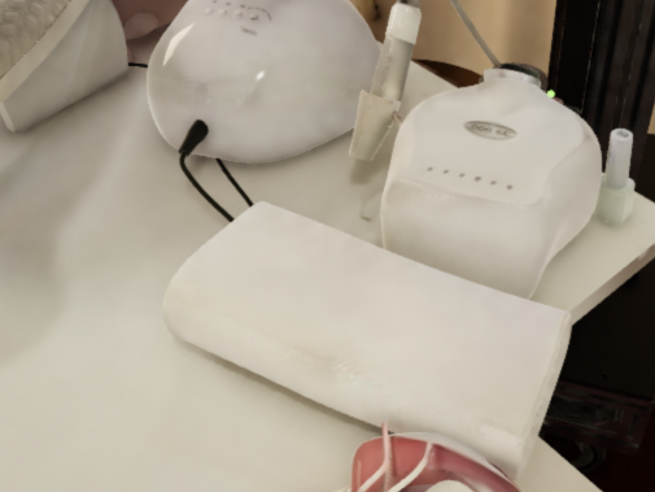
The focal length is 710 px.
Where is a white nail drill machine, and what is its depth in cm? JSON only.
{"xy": [512, 143], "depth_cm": 43.3}
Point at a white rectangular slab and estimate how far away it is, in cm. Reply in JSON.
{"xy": [458, 371], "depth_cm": 35.1}
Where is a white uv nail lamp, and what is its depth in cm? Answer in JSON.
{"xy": [273, 66], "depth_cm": 52.7}
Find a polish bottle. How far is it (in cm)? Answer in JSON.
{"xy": [615, 190], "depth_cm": 47.4}
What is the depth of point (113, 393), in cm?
40.3
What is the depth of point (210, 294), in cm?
39.0
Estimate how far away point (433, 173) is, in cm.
42.3
